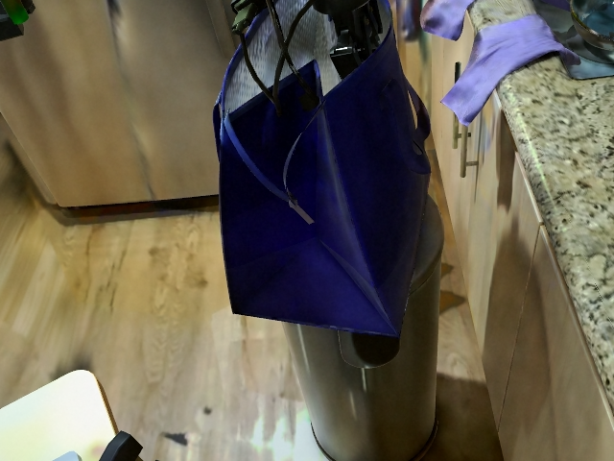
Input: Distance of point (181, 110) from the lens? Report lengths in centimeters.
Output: Approx. 172.1 cm
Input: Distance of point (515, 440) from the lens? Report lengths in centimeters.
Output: Approx. 110.3 cm
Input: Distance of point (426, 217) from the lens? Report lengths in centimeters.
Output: Approx. 96.2 cm
